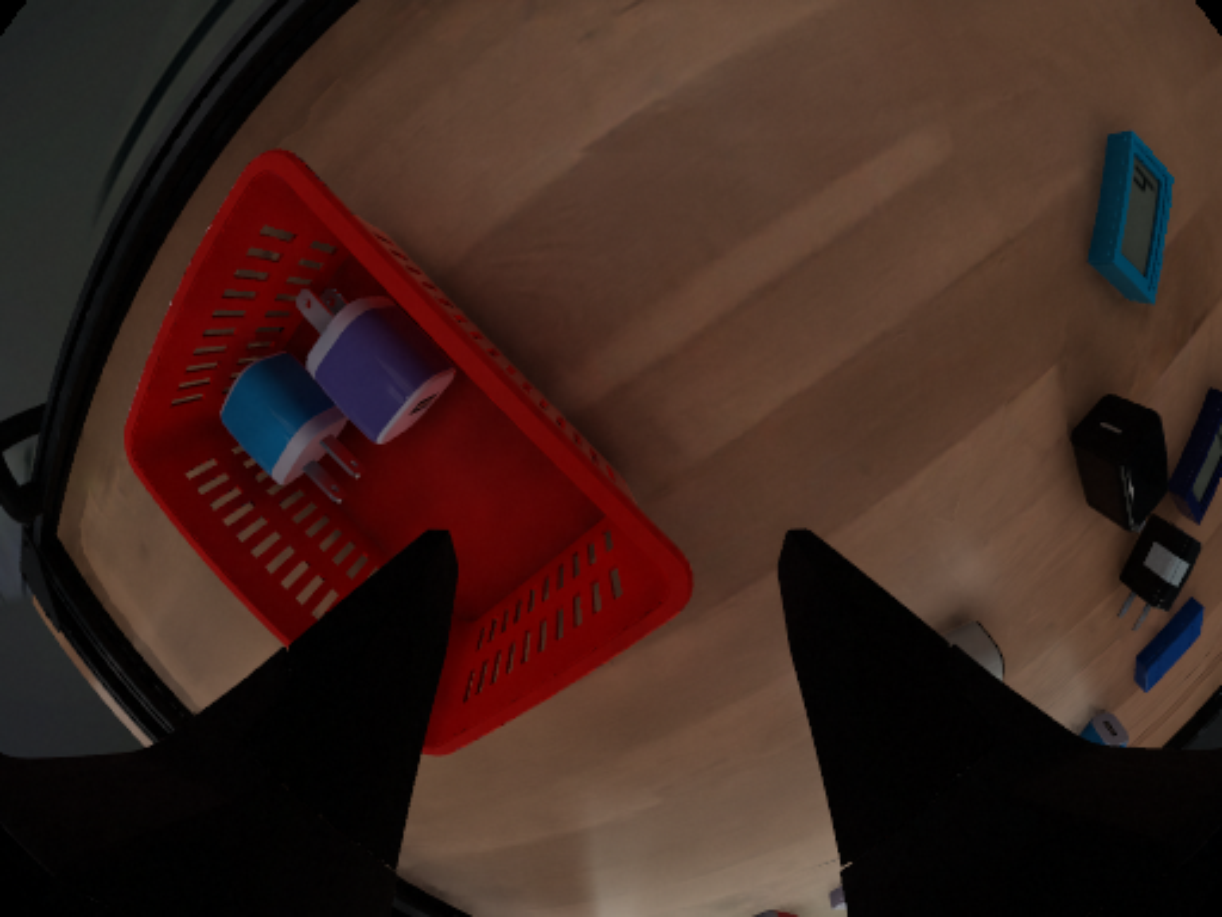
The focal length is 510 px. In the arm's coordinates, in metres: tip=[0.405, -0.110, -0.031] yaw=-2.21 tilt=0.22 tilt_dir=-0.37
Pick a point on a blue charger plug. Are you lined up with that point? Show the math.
Blue charger plug: pixel (282, 433)
Spot straight below the gripper: (622, 511)
Gap right in the image ≈ -0.100 m
Gap up in the image ≈ 0.008 m
Image right, in the arm's axes = (cos(yaw), sin(yaw)) = (cos(-2.21), sin(-2.21)) = (-0.597, -0.803)
Image up, in the arm's axes = (-sin(yaw), cos(yaw)) = (0.803, -0.597)
Move = gap right × image right + gap up × image up = -0.100 × (-0.597, -0.803) + 0.008 × (0.803, -0.597) = (0.066, 0.076) m
New position = tip + move = (0.405, -0.110) + (0.066, 0.076) = (0.471, -0.034) m
Distance to move = √(0.066² + 0.076²) = 0.101 m
Lined up (within 0.02 m)? 0.101 ≥ 0.02, so no
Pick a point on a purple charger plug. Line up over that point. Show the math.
Purple charger plug: pixel (380, 342)
Spot straight below the gripper: (622, 511)
Gap right in the image ≈ -0.062 m
Gap up in the image ≈ 0.032 m
Image right, in the arm's axes = (cos(yaw), sin(yaw)) = (cos(-2.21), sin(-2.21)) = (-0.597, -0.803)
Image up, in the arm's axes = (-sin(yaw), cos(yaw)) = (0.803, -0.597)
Move = gap right × image right + gap up × image up = -0.062 × (-0.597, -0.803) + 0.032 × (0.803, -0.597) = (0.063, 0.031) m
New position = tip + move = (0.405, -0.110) + (0.063, 0.031) = (0.468, -0.079) m
Distance to move = √(0.063² + 0.031²) = 0.070 m
Lined up before moving (within 0.02 m)? 0.070 ≥ 0.02, so no
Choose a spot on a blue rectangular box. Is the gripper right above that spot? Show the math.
Blue rectangular box: pixel (1153, 662)
Spot straight below the gripper: (622, 511)
Gap right in the image ≈ 0.324 m
Gap up in the image ≈ -0.126 m
Image right, in the arm's axes = (cos(yaw), sin(yaw)) = (cos(-2.21), sin(-2.21)) = (-0.597, -0.803)
Image up, in the arm's axes = (-sin(yaw), cos(yaw)) = (0.803, -0.597)
Move = gap right × image right + gap up × image up = 0.324 × (-0.597, -0.803) + (-0.126) × (0.803, -0.597) = (-0.295, -0.185) m
New position = tip + move = (0.405, -0.110) + (-0.295, -0.185) = (0.110, -0.295) m
Distance to move = √((-0.295)² + (-0.185)²) = 0.348 m
Lined up (within 0.02 m)? 0.348 ≥ 0.02, so no
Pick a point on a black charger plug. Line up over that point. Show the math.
Black charger plug: pixel (1153, 581)
Spot straight below the gripper: (622, 511)
Gap right in the image ≈ 0.245 m
Gap up in the image ≈ -0.053 m
Image right, in the arm's axes = (cos(yaw), sin(yaw)) = (cos(-2.21), sin(-2.21)) = (-0.597, -0.803)
Image up, in the arm's axes = (-sin(yaw), cos(yaw)) = (0.803, -0.597)
Move = gap right × image right + gap up × image up = 0.245 × (-0.597, -0.803) + (-0.053) × (0.803, -0.597) = (-0.189, -0.165) m
New position = tip + move = (0.405, -0.110) + (-0.189, -0.165) = (0.216, -0.275) m
Distance to move = √((-0.189)² + (-0.165)²) = 0.251 m
Lined up before moving (within 0.02 m)? 0.251 ≥ 0.02, so no
